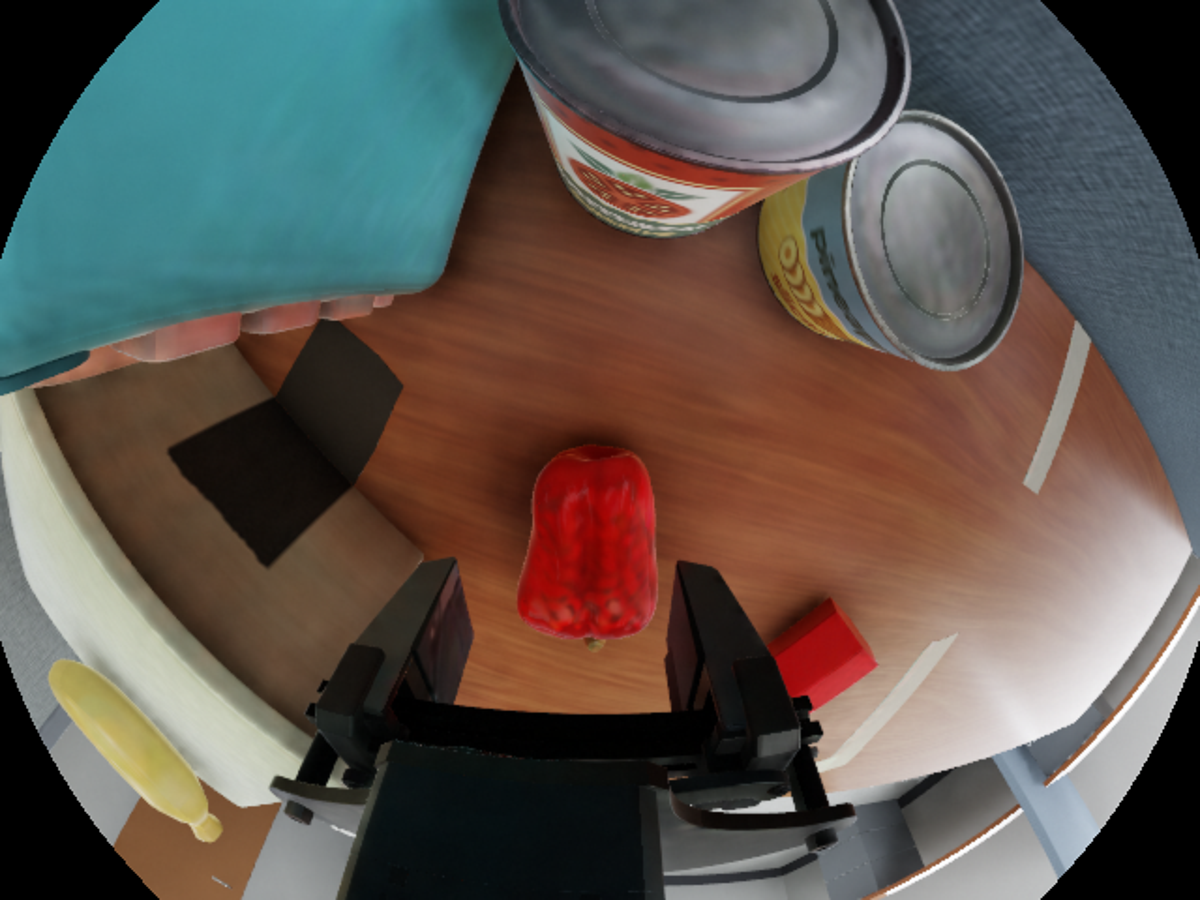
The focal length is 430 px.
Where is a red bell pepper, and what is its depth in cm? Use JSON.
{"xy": [572, 595], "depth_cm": 12.4}
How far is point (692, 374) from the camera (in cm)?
14.0
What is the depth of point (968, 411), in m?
0.143
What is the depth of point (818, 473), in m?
0.153
